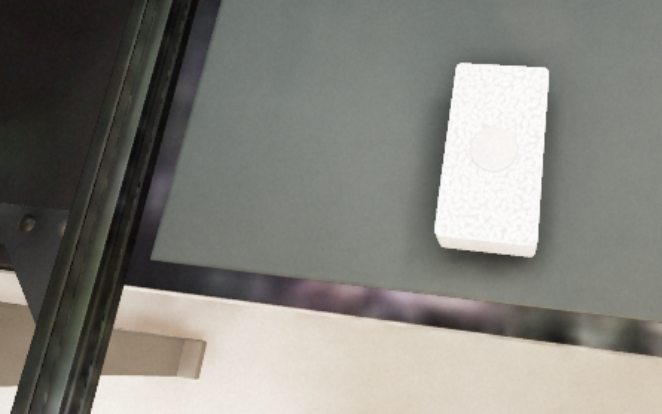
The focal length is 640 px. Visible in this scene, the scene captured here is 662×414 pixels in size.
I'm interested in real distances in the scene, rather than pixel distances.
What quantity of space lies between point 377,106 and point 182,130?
0.289 feet

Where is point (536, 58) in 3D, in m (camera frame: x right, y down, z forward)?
(0.085, -0.062, 0.254)

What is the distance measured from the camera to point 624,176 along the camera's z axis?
23.3cm

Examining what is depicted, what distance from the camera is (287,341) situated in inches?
41.00

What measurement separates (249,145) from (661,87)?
17.2 cm

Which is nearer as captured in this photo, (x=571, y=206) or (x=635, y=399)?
(x=571, y=206)

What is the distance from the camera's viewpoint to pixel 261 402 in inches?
40.50

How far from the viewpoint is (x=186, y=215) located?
10.96 inches

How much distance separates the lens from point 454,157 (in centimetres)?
23.1

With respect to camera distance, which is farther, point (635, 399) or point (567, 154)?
point (635, 399)

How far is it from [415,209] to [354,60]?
0.073 m

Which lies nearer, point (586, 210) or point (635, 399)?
point (586, 210)

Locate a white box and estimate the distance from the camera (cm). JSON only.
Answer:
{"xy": [485, 112], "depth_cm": 23.2}

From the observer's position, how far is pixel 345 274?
25.3 centimetres

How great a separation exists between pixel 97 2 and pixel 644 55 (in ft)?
0.847

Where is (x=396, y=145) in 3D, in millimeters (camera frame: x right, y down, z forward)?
(27, -26, 261)

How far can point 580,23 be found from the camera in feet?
0.828

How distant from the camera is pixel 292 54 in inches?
11.24
